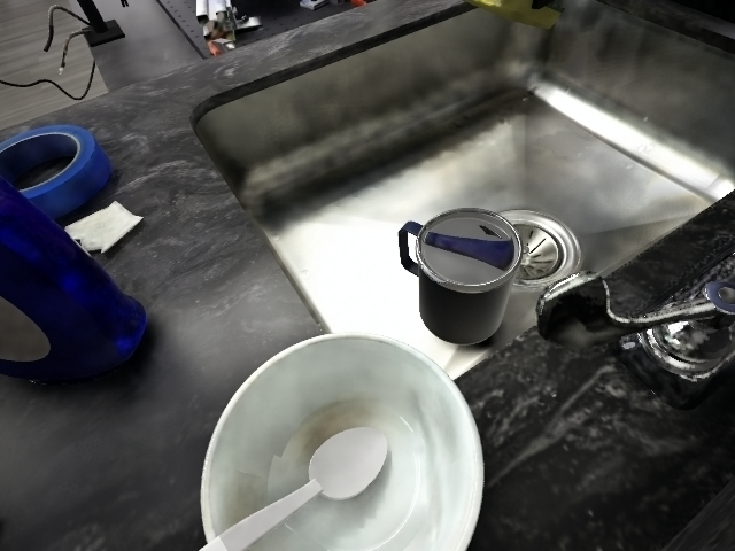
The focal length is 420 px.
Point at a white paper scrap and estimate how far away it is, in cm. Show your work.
Location: (114, 220)
Edges: (81, 243), (123, 206)
Apparent size = sqrt((123 - 81)^2 + (243 - 206)^2) = 56 px
Physical size: about 4.3 cm
Distance = focal length * physical size / apparent size = 420 * 4.3 / 56 = 32.2 cm
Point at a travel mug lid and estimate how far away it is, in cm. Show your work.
Location: (467, 253)
Edges: (414, 249), (523, 249)
Apparent size = 523 - 414 = 109 px
Physical size: about 9.1 cm
Distance = focal length * physical size / apparent size = 420 * 9.1 / 109 = 35.1 cm
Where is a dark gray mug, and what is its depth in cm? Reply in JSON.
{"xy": [469, 325], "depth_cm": 38.8}
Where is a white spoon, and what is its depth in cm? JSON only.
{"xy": [338, 460], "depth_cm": 21.3}
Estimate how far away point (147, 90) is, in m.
0.472
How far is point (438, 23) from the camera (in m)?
0.565
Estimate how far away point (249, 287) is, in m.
0.299
